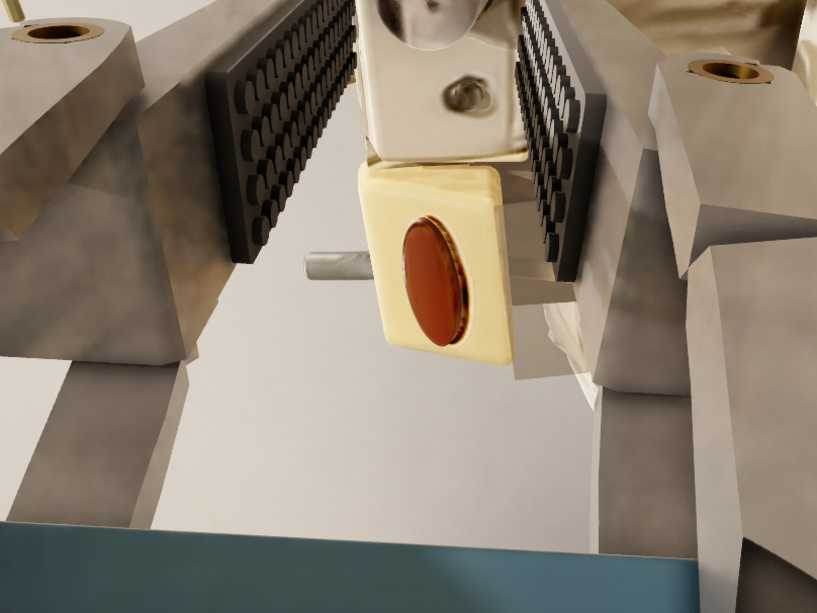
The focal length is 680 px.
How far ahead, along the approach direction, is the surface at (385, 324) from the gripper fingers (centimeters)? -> 3.6 centimeters.
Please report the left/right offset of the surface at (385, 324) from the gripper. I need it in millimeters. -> 19 millimeters left.
